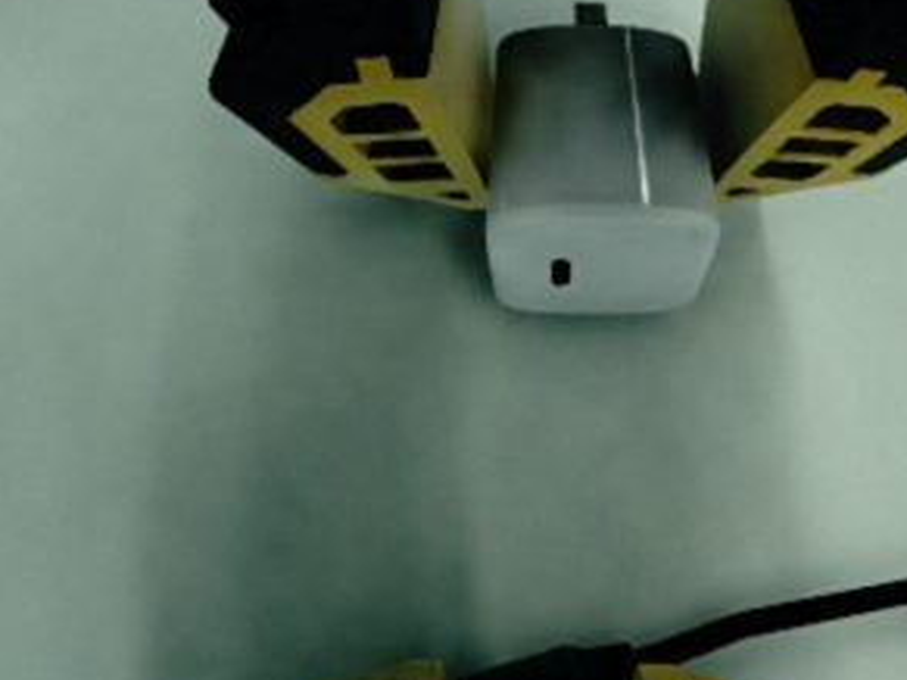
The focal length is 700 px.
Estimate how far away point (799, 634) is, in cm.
10.8
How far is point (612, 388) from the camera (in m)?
0.124
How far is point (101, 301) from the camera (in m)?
0.134
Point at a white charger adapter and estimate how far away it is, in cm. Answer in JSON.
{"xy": [606, 98], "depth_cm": 10.4}
